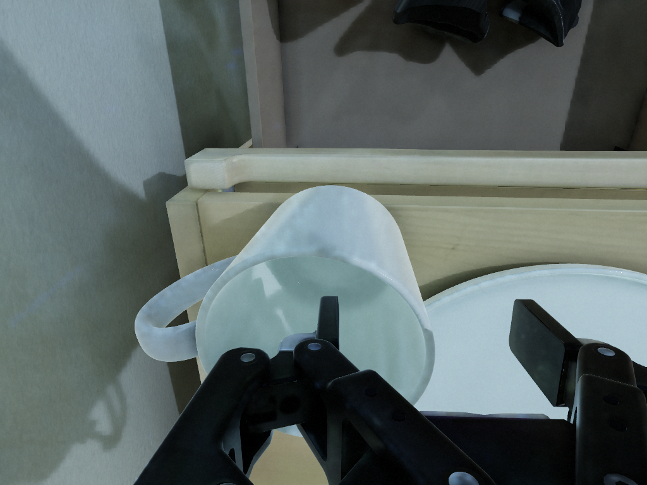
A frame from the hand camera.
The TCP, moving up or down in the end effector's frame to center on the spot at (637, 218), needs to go 25 mm up.
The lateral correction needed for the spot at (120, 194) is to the left.
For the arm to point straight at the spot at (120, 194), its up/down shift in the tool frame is 15 mm up.
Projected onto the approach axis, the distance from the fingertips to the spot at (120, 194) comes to 199 mm.
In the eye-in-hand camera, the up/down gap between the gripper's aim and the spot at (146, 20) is 174 mm up.
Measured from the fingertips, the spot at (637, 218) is 148 mm away.
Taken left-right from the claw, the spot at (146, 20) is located 228 mm to the left.
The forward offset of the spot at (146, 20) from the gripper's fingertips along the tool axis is 277 mm.
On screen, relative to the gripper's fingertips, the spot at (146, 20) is higher.
